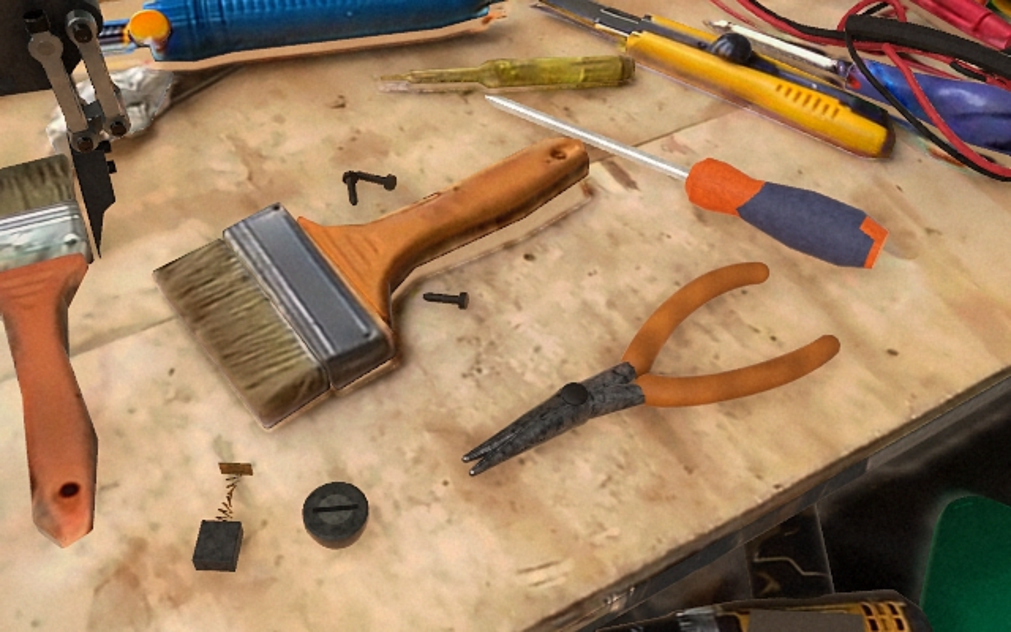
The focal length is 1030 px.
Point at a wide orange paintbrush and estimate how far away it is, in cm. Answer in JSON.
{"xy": [307, 289], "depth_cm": 42.0}
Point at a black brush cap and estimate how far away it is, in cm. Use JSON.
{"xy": [346, 509], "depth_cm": 36.5}
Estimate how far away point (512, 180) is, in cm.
46.2
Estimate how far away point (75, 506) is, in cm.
34.5
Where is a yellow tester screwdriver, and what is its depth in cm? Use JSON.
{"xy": [485, 75], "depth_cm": 53.4}
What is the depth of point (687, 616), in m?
0.490
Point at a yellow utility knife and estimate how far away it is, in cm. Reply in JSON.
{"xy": [776, 82], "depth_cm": 53.3}
